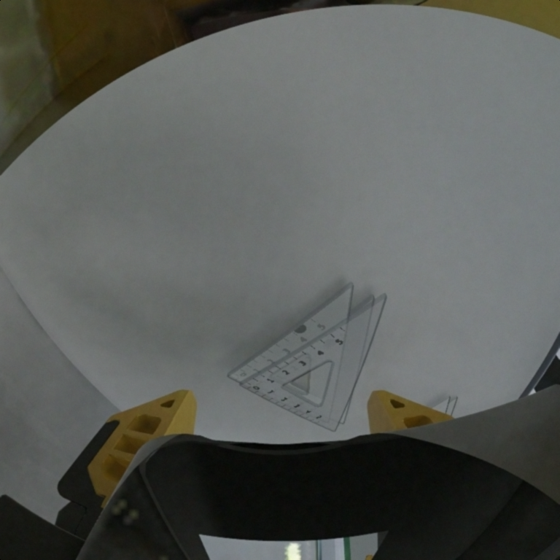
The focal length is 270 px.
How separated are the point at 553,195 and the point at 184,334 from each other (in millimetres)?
178

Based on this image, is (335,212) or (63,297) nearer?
(335,212)

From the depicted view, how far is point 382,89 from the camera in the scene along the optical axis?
2.40 inches

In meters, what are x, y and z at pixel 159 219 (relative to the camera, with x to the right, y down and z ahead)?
(-0.041, -0.021, 0.085)

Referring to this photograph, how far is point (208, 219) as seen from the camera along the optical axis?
86 mm

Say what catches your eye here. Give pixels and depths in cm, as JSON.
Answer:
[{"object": "stacked small set square", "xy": [303, 332], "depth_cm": 10.7}]

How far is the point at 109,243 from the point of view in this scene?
0.297 ft

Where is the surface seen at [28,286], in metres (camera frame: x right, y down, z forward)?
(-0.138, 0.003, 0.104)

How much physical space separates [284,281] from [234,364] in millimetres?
55

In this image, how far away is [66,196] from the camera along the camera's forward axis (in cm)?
7.9

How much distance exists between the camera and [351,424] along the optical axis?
16.5 centimetres

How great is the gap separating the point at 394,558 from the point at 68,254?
5.38 inches

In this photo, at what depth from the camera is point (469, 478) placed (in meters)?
0.02

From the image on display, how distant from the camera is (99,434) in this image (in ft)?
0.23

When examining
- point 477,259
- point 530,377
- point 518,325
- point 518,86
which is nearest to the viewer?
point 518,86

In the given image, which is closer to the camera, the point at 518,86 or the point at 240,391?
the point at 518,86

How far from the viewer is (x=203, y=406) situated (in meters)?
0.15

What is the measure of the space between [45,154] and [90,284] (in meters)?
0.06
